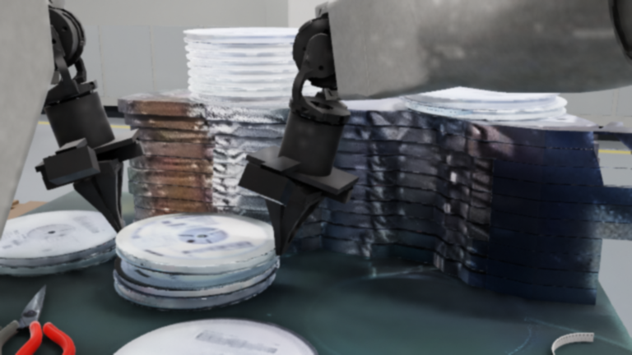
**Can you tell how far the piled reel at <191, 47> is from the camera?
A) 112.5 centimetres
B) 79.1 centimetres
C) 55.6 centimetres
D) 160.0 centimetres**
B

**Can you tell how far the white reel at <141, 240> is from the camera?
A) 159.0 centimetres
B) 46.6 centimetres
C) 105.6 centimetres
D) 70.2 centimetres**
D

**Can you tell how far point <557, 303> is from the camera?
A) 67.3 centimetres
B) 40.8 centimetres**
A

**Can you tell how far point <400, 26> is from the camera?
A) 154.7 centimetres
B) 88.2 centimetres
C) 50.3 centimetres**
C

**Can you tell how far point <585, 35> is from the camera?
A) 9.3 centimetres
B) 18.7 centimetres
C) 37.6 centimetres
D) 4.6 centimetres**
C

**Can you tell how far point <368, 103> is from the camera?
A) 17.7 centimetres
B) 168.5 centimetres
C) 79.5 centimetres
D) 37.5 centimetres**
C

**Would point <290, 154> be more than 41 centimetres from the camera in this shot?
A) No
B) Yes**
B

